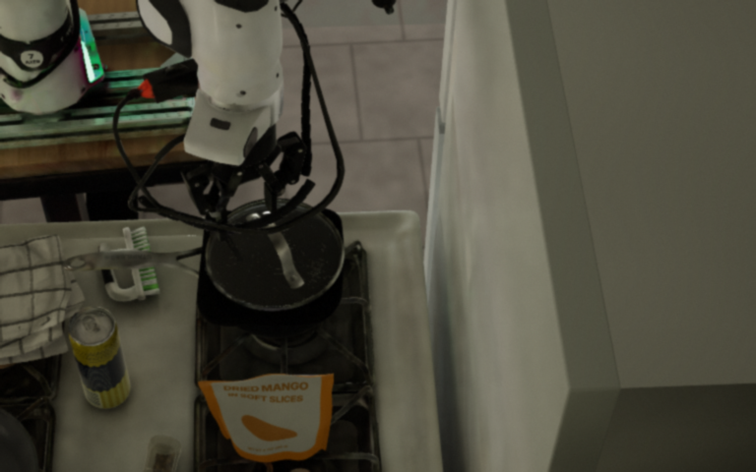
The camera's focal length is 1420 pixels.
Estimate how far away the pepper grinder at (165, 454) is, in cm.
163.5
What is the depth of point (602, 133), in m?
1.191
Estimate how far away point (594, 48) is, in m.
1.250
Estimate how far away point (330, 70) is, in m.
3.326
